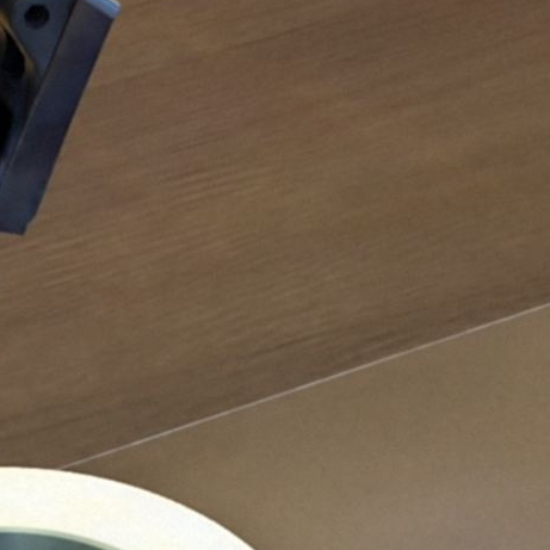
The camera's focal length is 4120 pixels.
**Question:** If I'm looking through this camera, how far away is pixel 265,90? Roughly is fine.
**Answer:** The camera is 115cm from pixel 265,90.

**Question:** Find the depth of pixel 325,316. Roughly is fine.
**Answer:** 107cm from the camera.

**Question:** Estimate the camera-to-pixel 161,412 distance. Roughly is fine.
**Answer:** 103cm, roughly.

